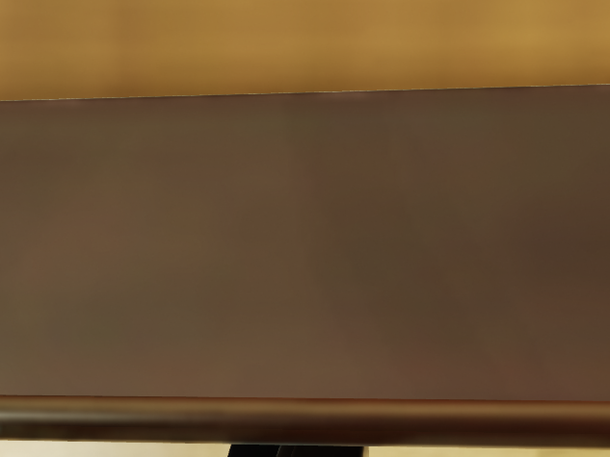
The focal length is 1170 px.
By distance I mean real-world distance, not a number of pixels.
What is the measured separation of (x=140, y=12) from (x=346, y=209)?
11.1cm

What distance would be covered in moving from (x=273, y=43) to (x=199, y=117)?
99mm

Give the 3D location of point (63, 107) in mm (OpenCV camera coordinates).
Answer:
(-16, -8, 76)

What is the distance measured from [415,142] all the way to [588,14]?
0.10m

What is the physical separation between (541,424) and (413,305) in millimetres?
10

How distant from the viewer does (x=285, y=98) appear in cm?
7.4

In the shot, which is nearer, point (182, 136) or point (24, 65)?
point (182, 136)

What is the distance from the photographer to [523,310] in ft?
0.23

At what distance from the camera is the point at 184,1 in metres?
0.17

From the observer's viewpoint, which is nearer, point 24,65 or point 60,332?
point 60,332

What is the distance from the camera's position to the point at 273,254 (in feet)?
0.24

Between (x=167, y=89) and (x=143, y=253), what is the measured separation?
102 mm

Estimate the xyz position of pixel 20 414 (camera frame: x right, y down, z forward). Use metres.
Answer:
(-0.018, 0.012, 0.073)

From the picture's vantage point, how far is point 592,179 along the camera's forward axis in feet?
0.23

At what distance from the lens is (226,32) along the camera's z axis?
173 mm

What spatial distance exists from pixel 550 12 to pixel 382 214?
0.10 meters

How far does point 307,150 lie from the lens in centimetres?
7.3

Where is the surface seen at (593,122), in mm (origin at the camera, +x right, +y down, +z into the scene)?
(17, -6, 71)

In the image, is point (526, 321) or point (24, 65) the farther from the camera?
point (24, 65)

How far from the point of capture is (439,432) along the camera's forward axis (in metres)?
0.07

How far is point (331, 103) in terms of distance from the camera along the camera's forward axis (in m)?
0.07
